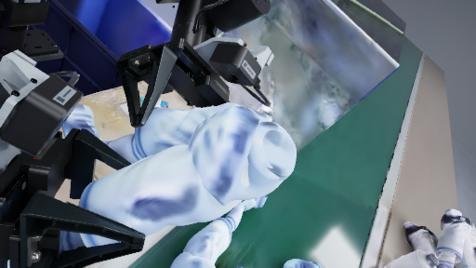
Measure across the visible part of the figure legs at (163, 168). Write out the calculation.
True span ≈ 17.4 cm
Opposite edges: (85, 187), (290, 138)
Span in pixels = √((290 - 85)² + (187 - 138)²) = 211 px
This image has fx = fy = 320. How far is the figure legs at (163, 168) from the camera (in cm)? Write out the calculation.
Distance = focal length × true span / span in pixels = 320 × 17.4 / 211 = 26.4 cm
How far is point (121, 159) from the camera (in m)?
0.291
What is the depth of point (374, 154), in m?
1.401
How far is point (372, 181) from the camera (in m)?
1.231
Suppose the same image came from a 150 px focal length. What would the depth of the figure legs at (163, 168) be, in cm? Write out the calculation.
Distance = focal length × true span / span in pixels = 150 × 17.4 / 211 = 12.4 cm
